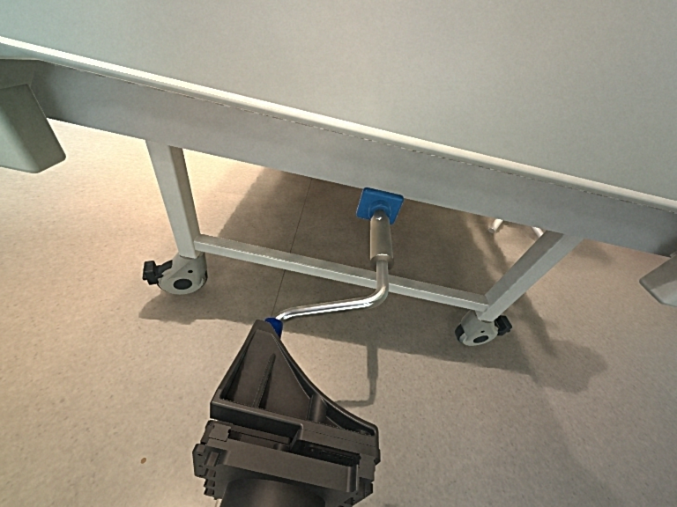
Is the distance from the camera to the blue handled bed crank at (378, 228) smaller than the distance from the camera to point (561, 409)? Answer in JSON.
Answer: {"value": true}
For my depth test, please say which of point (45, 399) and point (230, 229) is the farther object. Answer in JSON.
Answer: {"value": "point (230, 229)"}
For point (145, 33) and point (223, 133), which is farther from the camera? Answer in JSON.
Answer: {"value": "point (223, 133)"}
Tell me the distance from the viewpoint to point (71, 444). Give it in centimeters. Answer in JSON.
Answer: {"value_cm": 42.5}
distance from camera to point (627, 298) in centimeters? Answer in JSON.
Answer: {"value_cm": 102.2}
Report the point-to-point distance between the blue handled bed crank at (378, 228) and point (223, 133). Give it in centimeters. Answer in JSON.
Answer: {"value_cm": 20.8}
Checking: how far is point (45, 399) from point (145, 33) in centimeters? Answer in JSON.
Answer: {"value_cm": 62.0}
